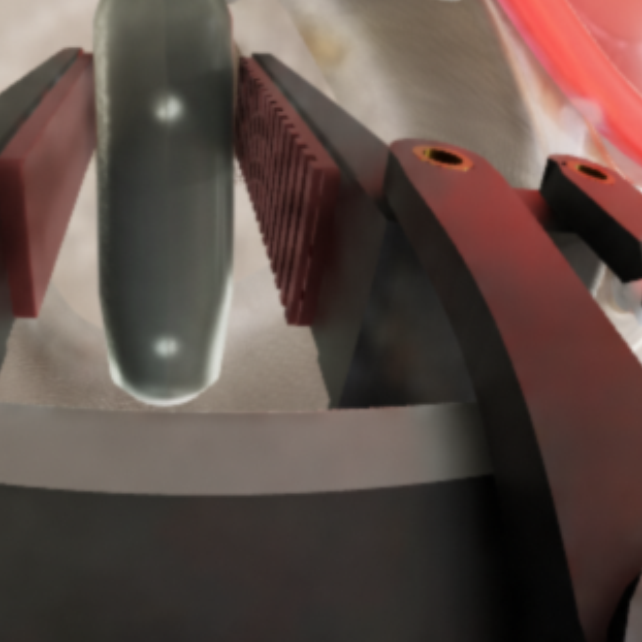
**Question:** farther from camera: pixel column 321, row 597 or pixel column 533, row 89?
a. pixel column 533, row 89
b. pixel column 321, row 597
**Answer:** a. pixel column 533, row 89

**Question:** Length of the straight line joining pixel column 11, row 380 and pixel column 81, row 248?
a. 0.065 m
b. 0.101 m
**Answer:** b. 0.101 m

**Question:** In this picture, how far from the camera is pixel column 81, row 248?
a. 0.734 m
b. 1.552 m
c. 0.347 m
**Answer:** c. 0.347 m

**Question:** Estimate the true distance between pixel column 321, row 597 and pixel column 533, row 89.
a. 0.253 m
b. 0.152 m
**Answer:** a. 0.253 m

